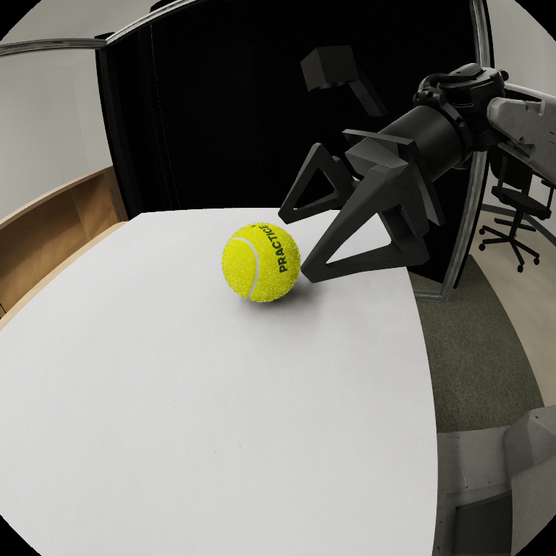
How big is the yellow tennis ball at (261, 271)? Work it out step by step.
Actual span ≈ 6.3 cm
Edge pixels: (261, 222), (261, 302)
Apparent span = 302 − 222 = 80 px
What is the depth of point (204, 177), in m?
1.267
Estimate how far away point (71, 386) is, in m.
0.145
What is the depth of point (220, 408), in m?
0.139
